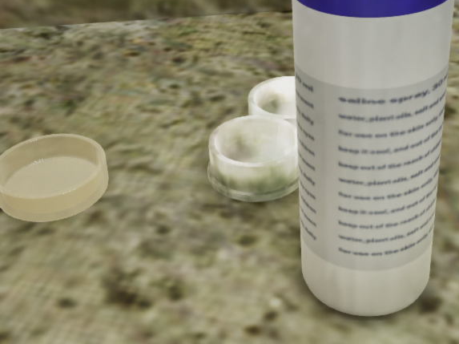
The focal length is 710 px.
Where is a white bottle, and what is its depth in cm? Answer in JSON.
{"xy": [396, 61], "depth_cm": 14.4}
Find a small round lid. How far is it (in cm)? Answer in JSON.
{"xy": [50, 184], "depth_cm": 23.3}
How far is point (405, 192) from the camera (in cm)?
16.3
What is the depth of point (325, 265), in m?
0.179
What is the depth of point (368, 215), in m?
0.165
